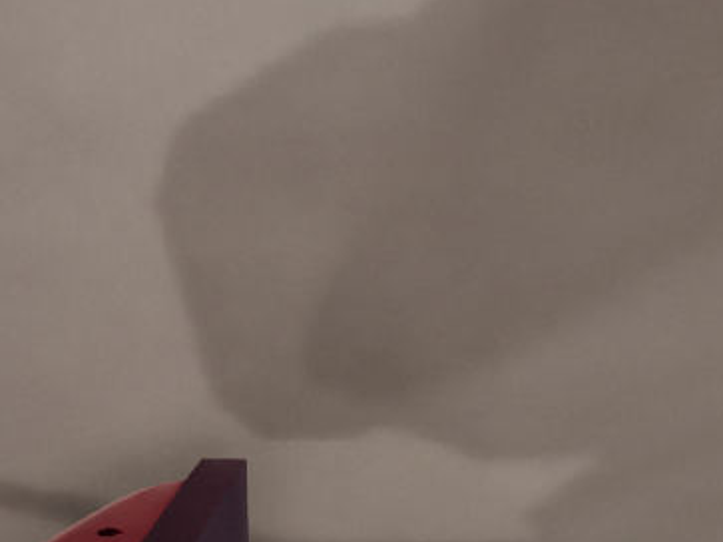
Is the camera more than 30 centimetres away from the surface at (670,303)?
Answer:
no
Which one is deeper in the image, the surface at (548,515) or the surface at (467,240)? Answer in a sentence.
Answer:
Of the surface at (467,240) and the surface at (548,515), the one with the larger depth is the surface at (548,515).
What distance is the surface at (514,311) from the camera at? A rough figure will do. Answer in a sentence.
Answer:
From where the picture was taken, the surface at (514,311) is about 13 centimetres away.
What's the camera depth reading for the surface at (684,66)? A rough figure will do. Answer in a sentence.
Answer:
From the lens, the surface at (684,66) is about 11 centimetres away.
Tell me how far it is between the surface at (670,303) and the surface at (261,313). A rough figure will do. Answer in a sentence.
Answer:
The vector from the surface at (670,303) to the surface at (261,313) has a length of 4 centimetres.
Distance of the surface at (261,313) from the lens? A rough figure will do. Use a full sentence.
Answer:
The distance from the camera to the surface at (261,313) comes out to 12 centimetres.
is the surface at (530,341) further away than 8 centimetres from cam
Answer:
yes
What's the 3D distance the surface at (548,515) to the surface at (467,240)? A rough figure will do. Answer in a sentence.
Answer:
The surface at (548,515) and the surface at (467,240) sit about 3 centimetres from each other.
